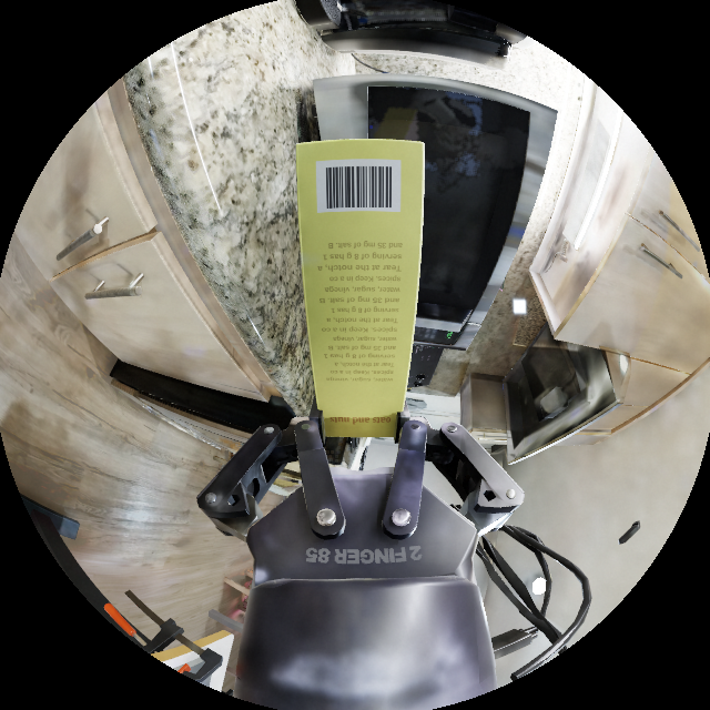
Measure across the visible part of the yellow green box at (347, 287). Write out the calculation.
True size ≈ 4.7 cm
Edge pixels: (303, 287), (418, 287)
Size in the image = 418 − 303 = 115 px
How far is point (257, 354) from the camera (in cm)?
26.4
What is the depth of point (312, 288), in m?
0.100
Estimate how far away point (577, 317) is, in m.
0.450
